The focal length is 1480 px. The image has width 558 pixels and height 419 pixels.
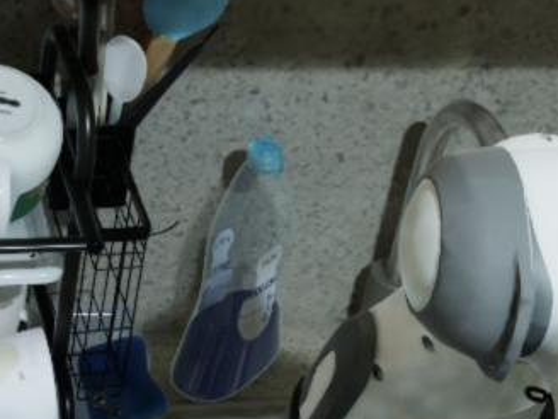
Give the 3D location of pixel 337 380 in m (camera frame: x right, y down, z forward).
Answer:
(0.037, 0.110, 0.955)

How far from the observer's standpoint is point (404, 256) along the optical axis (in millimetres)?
758

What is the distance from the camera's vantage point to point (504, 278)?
71.4cm

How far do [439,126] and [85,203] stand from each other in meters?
0.402

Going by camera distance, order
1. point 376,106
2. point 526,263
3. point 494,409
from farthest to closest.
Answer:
point 376,106
point 494,409
point 526,263

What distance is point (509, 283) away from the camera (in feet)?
2.341

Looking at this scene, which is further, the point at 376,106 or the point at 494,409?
the point at 376,106

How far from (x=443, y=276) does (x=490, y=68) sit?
783mm

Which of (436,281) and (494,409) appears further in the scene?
(494,409)

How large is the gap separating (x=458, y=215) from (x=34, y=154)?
0.508 meters

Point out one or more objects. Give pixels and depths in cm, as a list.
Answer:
- dish soap bottle (216, 353): 146.7 cm
- black dish rack (106, 155): 132.8 cm

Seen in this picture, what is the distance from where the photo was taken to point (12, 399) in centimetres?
124.7

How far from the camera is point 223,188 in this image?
1484mm

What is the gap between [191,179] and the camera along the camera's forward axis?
1.467m

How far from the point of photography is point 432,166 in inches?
30.10

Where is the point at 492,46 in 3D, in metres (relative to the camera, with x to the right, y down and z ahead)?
(0.206, -0.158, 1.467)

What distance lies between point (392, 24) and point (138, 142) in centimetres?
26.5

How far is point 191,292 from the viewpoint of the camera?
1.555 meters
